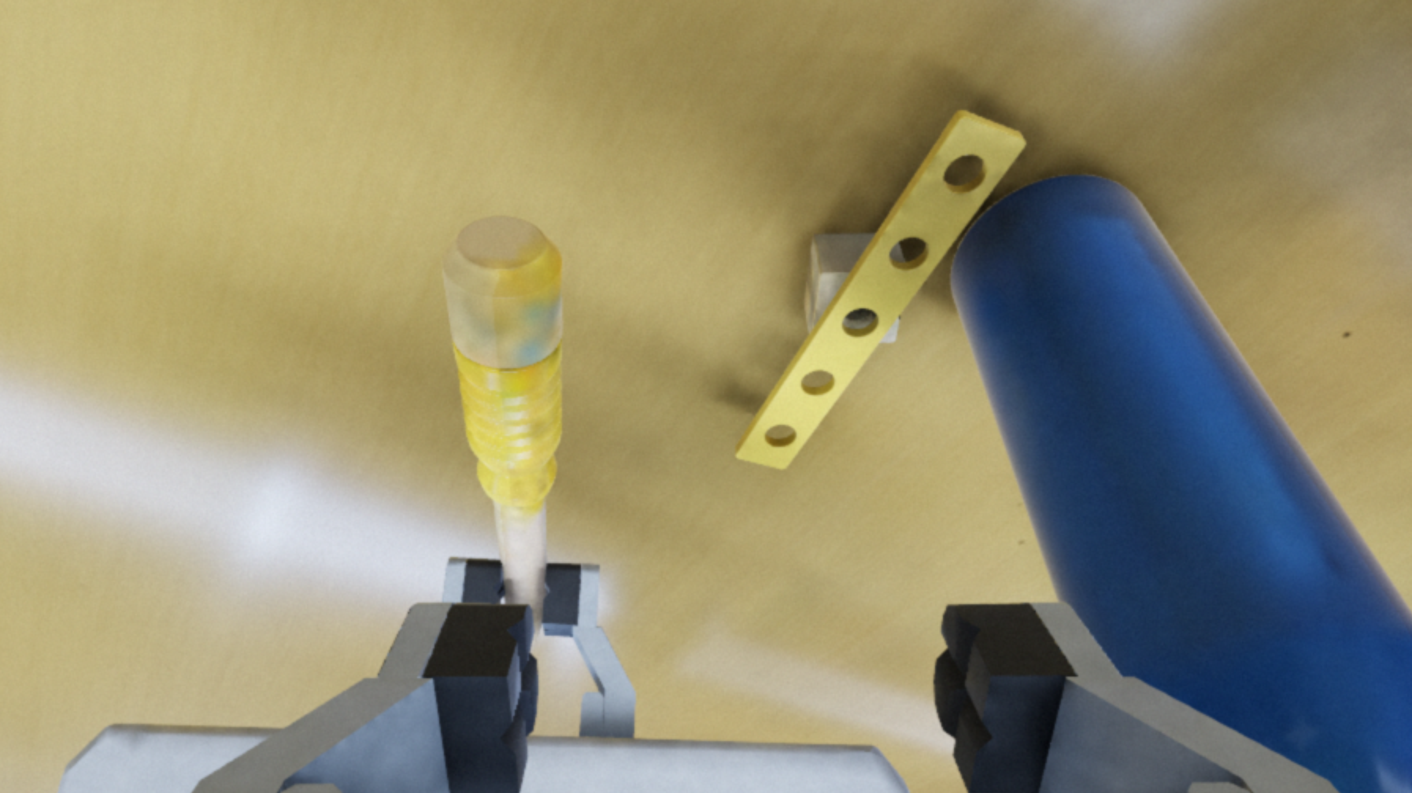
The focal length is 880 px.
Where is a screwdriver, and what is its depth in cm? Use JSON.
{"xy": [513, 321], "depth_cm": 16.2}
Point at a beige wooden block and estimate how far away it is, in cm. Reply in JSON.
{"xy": [830, 277], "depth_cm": 29.8}
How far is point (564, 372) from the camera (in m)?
0.362
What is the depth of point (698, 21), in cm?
26.1
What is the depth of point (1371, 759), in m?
0.165
